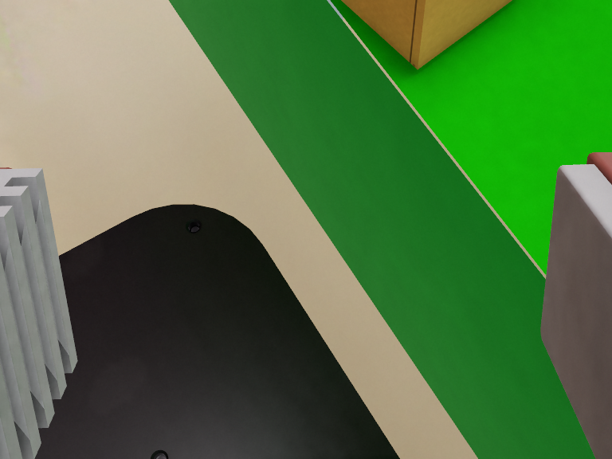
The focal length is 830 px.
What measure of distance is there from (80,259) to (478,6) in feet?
1.680

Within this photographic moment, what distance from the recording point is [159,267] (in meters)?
0.651

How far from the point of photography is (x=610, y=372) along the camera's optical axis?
0.060m

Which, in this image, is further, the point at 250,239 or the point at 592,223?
the point at 250,239

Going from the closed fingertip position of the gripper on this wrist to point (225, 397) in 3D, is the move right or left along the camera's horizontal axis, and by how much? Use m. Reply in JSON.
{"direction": "left", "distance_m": 0.058}

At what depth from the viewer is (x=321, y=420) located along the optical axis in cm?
59.4

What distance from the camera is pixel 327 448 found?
0.585 metres

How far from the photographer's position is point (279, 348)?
0.618 meters

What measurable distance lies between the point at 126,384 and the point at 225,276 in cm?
10.9

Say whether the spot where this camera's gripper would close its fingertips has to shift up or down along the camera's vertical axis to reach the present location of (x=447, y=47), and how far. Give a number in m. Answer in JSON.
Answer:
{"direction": "up", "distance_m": 0.048}

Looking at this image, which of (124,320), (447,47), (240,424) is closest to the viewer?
(447,47)

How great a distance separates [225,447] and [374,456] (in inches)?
4.15

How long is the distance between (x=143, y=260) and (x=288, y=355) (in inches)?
5.48

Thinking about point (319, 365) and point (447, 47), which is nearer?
point (447, 47)

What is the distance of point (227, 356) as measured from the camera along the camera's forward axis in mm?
617

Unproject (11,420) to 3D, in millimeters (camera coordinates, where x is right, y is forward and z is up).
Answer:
(-22, 64, -15)

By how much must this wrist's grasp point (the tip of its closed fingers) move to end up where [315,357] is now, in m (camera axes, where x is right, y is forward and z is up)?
(0.007, 0.537, -0.092)

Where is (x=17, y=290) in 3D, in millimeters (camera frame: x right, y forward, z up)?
(-23, 66, -5)

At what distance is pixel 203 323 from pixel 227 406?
0.218 ft

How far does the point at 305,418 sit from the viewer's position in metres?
0.595

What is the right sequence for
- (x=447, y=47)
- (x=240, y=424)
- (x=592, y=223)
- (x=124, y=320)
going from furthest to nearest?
(x=124, y=320) → (x=240, y=424) → (x=447, y=47) → (x=592, y=223)

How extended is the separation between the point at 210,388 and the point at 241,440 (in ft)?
0.147

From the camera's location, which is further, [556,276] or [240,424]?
[240,424]

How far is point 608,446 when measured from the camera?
0.061 metres

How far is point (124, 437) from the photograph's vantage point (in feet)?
1.954

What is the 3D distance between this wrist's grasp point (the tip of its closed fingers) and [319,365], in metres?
0.543

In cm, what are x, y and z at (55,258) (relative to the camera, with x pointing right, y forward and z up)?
(-2.2, 7.5, -0.3)
